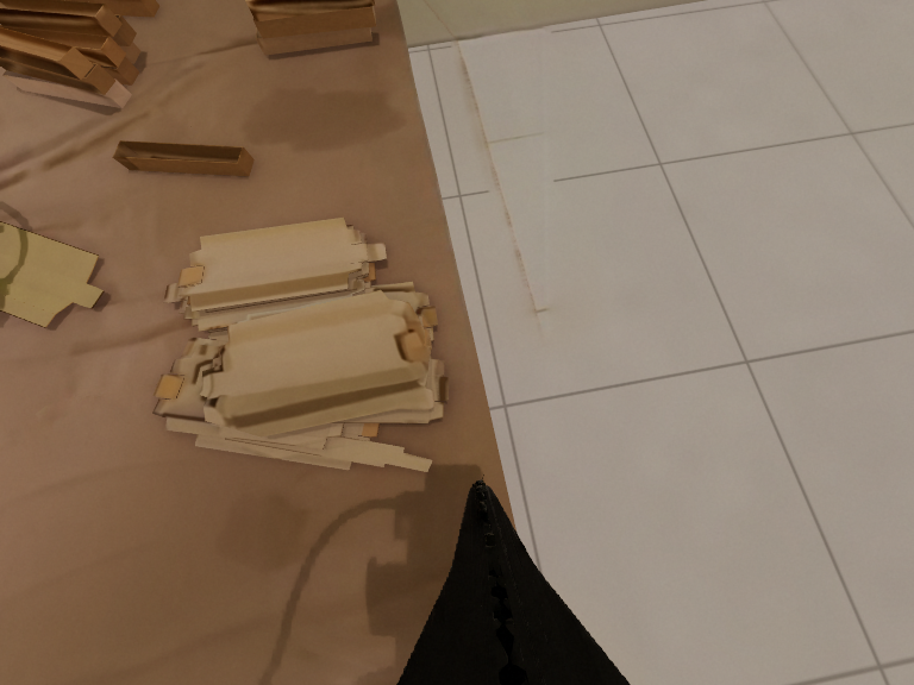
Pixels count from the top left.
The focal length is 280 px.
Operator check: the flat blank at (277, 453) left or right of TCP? left
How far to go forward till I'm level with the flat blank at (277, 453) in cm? 11.3cm
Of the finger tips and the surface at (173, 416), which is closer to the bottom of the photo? the finger tips
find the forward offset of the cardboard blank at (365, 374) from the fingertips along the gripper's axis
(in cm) 13.5cm
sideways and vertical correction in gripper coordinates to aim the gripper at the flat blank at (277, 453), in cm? left 15.5cm, down 8.8cm
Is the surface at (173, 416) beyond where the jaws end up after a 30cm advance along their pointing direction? no
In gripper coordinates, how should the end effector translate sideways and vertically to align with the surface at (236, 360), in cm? left 18.9cm, down 1.6cm
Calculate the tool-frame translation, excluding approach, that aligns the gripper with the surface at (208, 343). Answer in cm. left 23.1cm, down 1.0cm
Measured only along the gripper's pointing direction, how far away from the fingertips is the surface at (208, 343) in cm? 16.6cm
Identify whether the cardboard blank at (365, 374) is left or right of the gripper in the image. left
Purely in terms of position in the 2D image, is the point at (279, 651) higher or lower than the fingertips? lower
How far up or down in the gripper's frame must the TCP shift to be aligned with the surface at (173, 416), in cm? down 5.9cm
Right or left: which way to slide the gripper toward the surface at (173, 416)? left
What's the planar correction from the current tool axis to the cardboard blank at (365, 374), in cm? left 8.2cm, down 2.5cm
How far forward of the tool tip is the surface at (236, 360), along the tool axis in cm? 14.1cm
